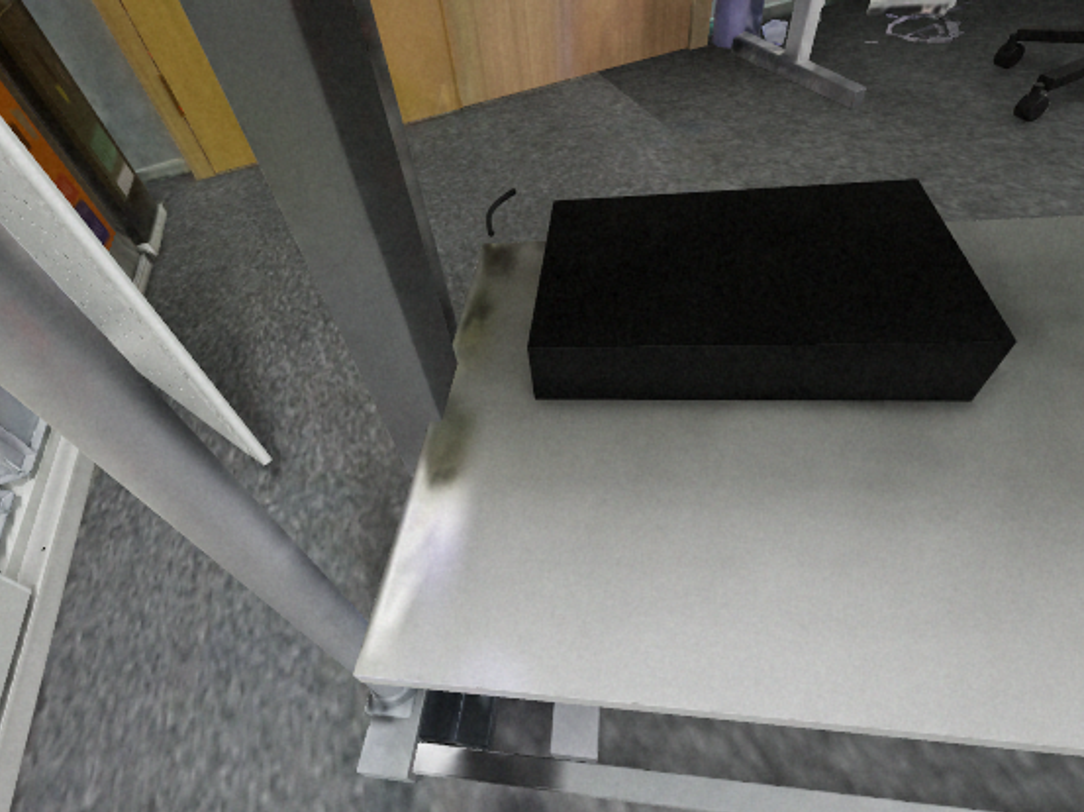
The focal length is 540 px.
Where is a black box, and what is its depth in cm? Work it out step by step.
Position in the image: (712, 299)
Opposite edges: (537, 290), (985, 290)
Size in pixels = 985 - 537 = 448 px
True size ≈ 36.4 cm
Distance = focal length × true size / size in pixels = 540 × 36.4 / 448 = 43.9 cm
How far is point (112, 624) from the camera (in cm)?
81.5
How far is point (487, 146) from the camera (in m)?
1.650
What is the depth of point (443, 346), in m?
0.513
